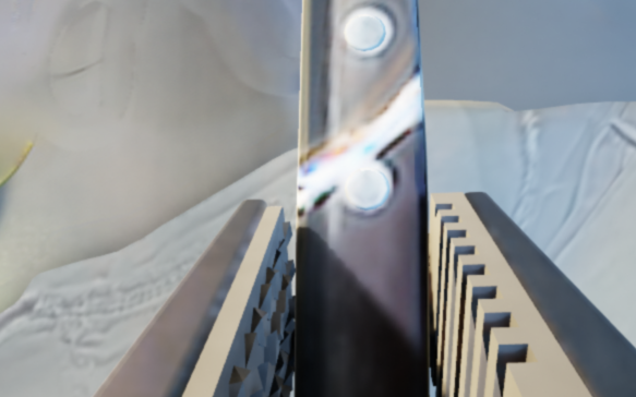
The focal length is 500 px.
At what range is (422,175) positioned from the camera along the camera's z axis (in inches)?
2.63

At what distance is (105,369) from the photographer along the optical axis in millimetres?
170

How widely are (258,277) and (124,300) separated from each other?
0.151 metres

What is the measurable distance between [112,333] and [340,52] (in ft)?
0.474

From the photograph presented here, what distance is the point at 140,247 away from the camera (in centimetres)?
18.5

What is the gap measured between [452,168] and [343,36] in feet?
0.321

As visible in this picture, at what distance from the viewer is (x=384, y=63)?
0.236ft

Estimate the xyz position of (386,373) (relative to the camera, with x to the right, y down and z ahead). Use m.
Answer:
(0.008, 0.021, 0.059)

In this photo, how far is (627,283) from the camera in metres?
0.153

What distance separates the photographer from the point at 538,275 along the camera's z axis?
0.136 feet

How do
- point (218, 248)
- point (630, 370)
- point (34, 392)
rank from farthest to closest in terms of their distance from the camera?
point (34, 392), point (218, 248), point (630, 370)

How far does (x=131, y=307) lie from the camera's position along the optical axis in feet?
0.586

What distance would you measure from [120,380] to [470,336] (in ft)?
0.091

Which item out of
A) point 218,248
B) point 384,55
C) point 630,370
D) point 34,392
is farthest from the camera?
point 34,392

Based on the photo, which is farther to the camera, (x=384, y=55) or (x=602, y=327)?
(x=384, y=55)

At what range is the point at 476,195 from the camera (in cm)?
6.1

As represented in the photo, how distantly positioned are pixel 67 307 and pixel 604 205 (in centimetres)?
19.5

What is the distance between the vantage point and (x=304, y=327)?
0.202 feet

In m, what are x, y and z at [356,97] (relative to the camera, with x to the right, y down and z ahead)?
(0.005, -0.014, 0.071)

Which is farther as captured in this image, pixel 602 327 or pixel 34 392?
pixel 34 392

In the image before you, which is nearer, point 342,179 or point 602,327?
point 602,327

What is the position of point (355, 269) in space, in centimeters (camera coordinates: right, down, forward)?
(0.5, 0.9, 6.3)
